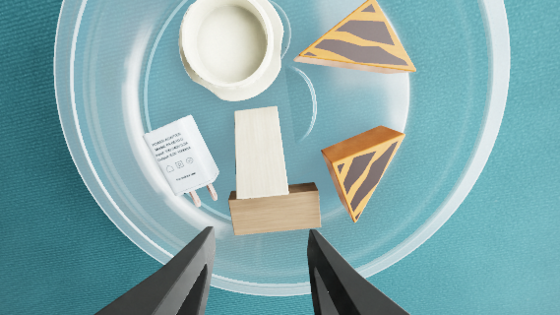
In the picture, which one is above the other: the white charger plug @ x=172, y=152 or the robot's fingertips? the white charger plug @ x=172, y=152
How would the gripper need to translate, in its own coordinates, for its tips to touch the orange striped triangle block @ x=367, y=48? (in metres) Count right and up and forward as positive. (+0.050, +0.077, +0.045)
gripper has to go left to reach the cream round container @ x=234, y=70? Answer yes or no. yes
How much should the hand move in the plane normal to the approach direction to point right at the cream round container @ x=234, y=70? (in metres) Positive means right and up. (-0.017, +0.065)
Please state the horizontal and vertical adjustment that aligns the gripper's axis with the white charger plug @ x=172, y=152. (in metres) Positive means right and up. (-0.054, +0.021)
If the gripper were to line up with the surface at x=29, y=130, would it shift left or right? left
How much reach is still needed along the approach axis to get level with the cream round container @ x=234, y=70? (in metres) 0.064
